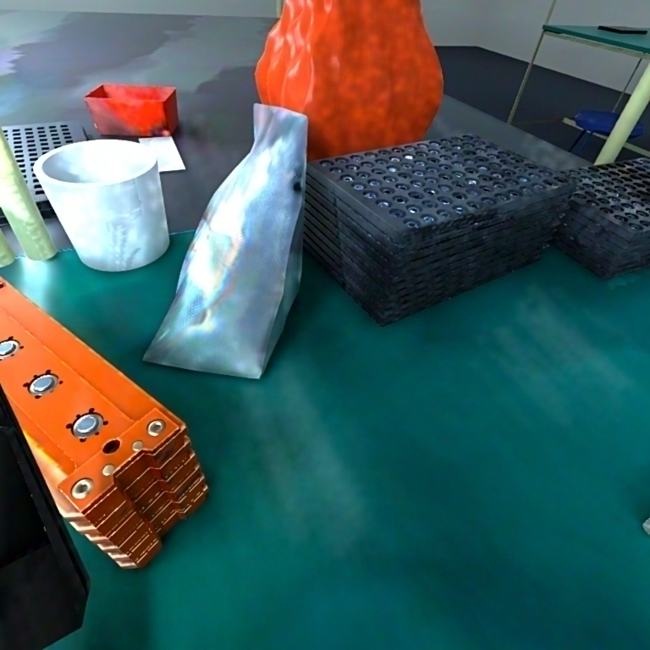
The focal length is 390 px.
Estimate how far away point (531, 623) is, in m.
0.224
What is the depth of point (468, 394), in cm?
33.8
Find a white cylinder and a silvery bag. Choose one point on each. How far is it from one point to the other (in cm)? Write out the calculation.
White cylinder: pixel (112, 237), depth ≈ 39.3 cm
Silvery bag: pixel (239, 239), depth ≈ 36.0 cm
Offset in the image plane ≈ 13.5 cm
Depth offset = 39.3 - 36.0 = 3.3 cm
Distance = √(offset in the image plane² + depth offset²) = √(13.5² + 3.3²) = 13.9 cm
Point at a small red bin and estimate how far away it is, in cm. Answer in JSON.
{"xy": [125, 111], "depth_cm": 66.4}
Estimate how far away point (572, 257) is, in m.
0.508
